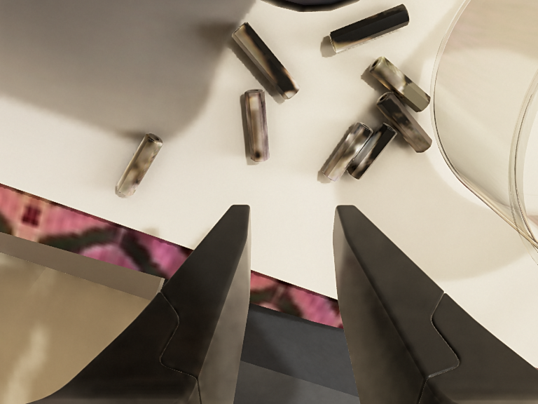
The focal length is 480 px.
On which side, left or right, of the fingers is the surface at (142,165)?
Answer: left
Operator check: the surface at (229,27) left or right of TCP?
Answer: left
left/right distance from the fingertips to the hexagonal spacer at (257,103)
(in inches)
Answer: 0.4 inches left
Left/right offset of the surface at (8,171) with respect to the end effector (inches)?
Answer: 3.8 inches left
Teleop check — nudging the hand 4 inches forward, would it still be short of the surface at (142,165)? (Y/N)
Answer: N
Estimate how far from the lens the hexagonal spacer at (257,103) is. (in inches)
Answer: approximately 6.0 inches
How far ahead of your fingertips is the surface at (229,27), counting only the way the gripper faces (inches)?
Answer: approximately 2.6 inches
